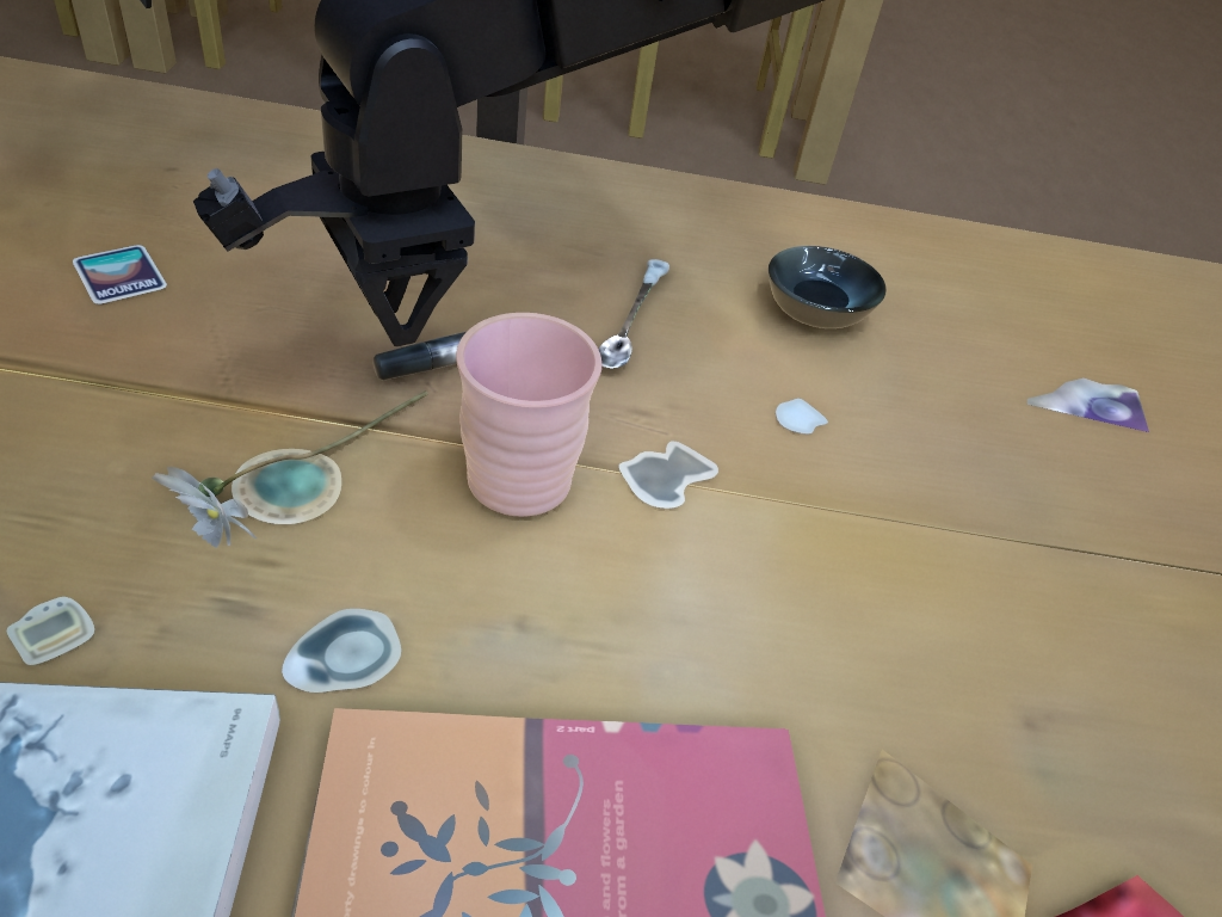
- In this picture, how far from the camera is the pink cup at (514, 359)?
1. 1.342 m
2. 0.886 m
3. 0.585 m
- 3. 0.585 m
- Which object, the long spoon at (610, 357) or the blue grey oval sticker at (364, 659), has more distance to the camera?
1. the blue grey oval sticker
2. the long spoon
- 2. the long spoon
- What's the overall length of the pink cup at (514, 359)?
1. 0.120 m
2. 0.036 m
3. 0.065 m
4. 0.219 m
- 1. 0.120 m
- Can the hand, opened 0.2 m, get around the dark glossy bowl at (809, 277)?
1. No
2. Yes
- 2. Yes
- how wide would u say the blue grey oval sticker at (364, 659) is
1. 0.040 m
2. 0.060 m
- 2. 0.060 m
- Wider than 0.06 m? I mean the pink cup at (514, 359).
1. Yes
2. No
- 1. Yes
- Depth to the dark glossy bowl at (809, 277), please.
1. 1.619 m
2. 0.793 m
- 2. 0.793 m
